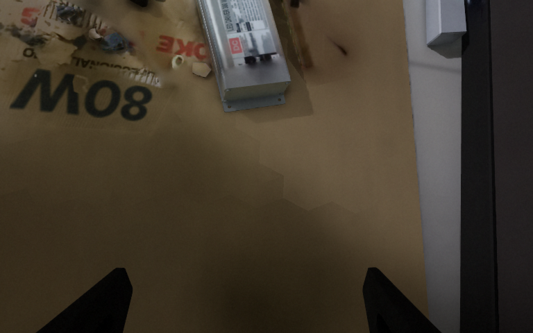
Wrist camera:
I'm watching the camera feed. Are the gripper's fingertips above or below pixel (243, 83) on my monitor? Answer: below
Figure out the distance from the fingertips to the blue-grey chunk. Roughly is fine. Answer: 13 inches
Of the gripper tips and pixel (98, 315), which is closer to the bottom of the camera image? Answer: pixel (98, 315)
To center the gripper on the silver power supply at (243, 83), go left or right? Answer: left
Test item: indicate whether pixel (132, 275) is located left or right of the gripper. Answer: left
